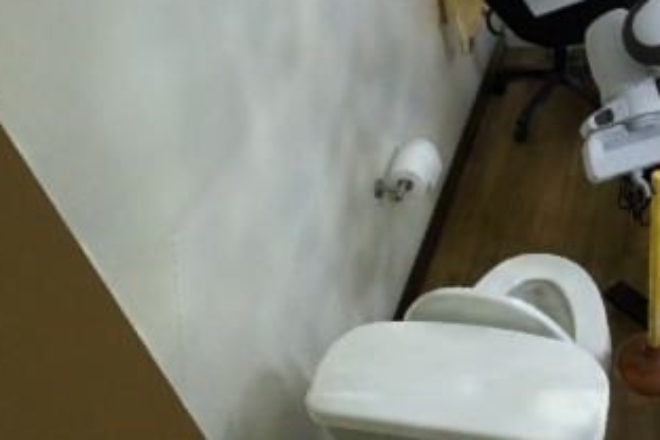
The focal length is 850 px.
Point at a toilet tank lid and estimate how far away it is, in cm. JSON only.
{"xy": [523, 390], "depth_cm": 133.0}
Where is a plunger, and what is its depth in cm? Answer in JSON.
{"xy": [646, 364], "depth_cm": 166.7}
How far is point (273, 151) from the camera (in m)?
1.646
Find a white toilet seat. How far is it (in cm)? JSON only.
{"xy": [587, 301], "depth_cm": 192.8}
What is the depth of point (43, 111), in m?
1.058
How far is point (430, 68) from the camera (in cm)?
253.8
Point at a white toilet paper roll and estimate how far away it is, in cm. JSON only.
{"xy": [413, 157], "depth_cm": 220.7}
